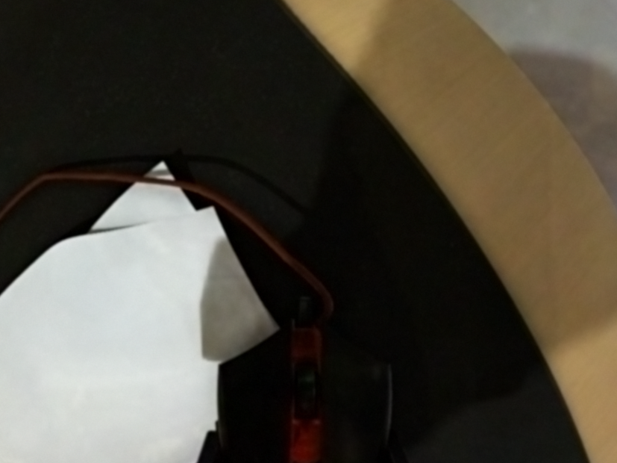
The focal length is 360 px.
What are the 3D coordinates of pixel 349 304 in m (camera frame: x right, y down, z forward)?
(0.021, 0.036, 0.175)

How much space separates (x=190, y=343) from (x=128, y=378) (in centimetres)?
4.5

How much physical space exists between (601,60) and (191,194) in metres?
0.577

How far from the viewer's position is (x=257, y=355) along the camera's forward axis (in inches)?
5.07

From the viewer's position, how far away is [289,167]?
0.180m

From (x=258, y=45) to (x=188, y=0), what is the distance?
53mm

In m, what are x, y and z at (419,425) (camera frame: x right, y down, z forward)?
(0.062, 0.106, 0.170)

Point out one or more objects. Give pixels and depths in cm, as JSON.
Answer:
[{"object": "thin red cable", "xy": [266, 236], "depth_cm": 14.6}]

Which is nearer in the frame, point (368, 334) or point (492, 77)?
point (368, 334)

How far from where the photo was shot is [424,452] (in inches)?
6.63

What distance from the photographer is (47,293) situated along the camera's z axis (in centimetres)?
15.9

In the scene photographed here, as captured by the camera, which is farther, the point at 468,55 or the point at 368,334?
the point at 468,55

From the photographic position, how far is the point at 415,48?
194 millimetres

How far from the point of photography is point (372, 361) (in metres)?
0.132

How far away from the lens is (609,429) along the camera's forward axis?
0.581ft

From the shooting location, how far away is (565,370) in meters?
0.180

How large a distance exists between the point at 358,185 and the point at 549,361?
0.545 ft
